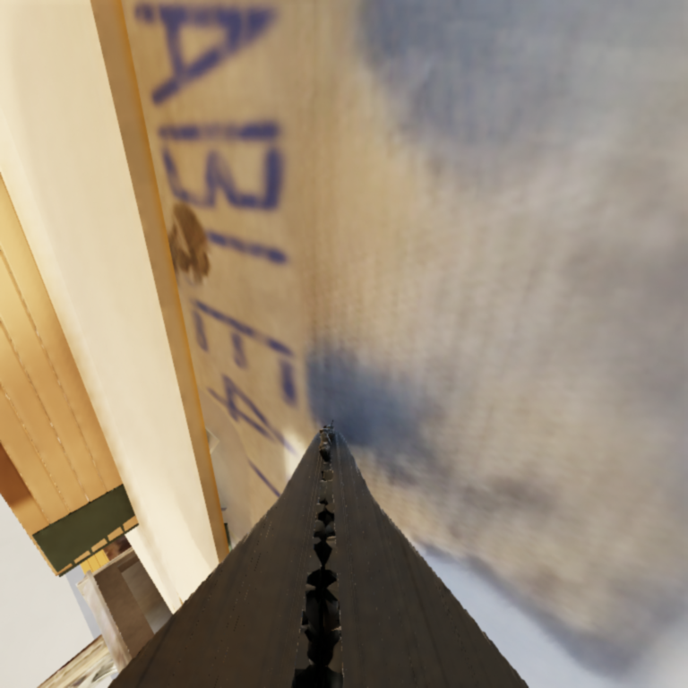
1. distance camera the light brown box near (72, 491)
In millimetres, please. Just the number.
192
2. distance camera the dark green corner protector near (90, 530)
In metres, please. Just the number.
0.209
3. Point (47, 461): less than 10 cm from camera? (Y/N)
N
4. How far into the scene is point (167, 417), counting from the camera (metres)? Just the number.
0.067
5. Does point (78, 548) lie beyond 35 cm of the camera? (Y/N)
N
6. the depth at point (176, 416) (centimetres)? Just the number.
6.2
